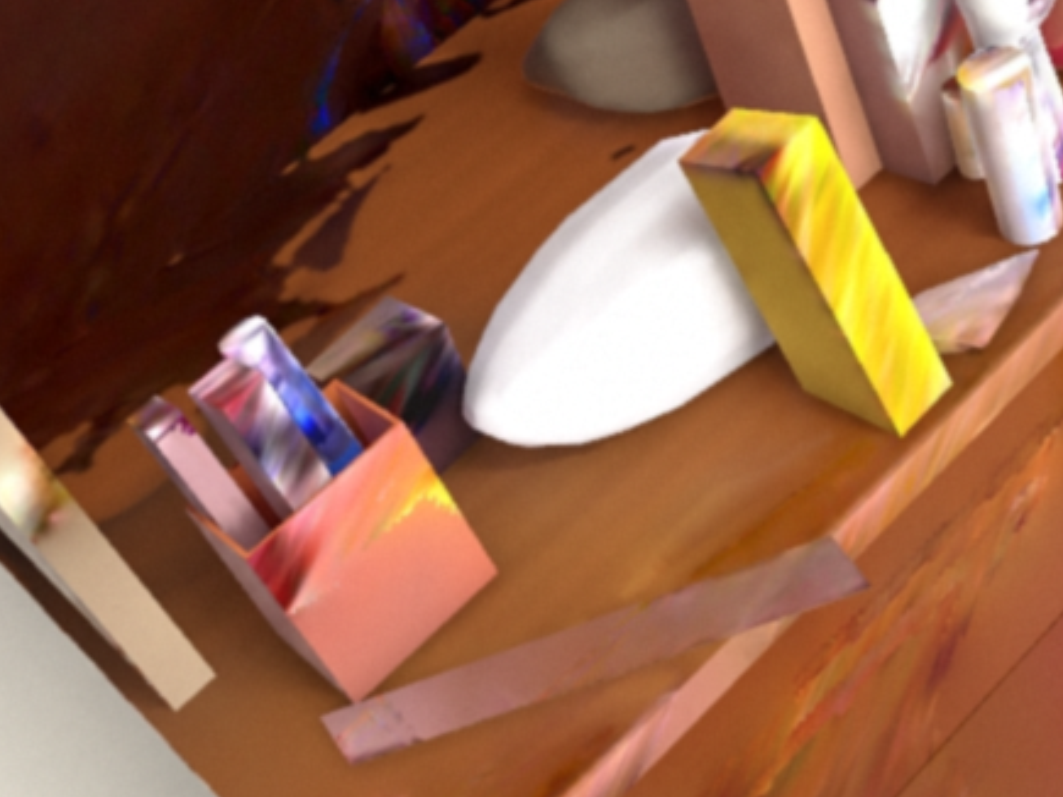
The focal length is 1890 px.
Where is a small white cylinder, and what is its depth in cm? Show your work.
Position in the image: (1008, 113)
Endpoints: (977, 153), (1047, 137)
Apparent size = √((1047 - 977)² + (153 - 137)²) = 72 px
Actual size ≈ 3.0 cm
Distance from the camera = focal length · actual size / apparent size = 1890 · 3.0 / 72 = 78.8 cm
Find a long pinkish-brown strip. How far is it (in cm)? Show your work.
Position in the image: (526, 683)
Endpoints: (335, 738), (852, 561)
Apparent size = √((852 - 335)² + (738 - 561)²) = 546 px
Actual size ≈ 21.8 cm
Distance from the camera = focal length · actual size / apparent size = 1890 · 21.8 / 546 = 75.5 cm
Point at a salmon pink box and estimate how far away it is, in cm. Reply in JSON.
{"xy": [399, 553], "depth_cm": 75.9}
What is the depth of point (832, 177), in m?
0.729
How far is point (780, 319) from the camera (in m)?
0.781
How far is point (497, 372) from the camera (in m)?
0.808
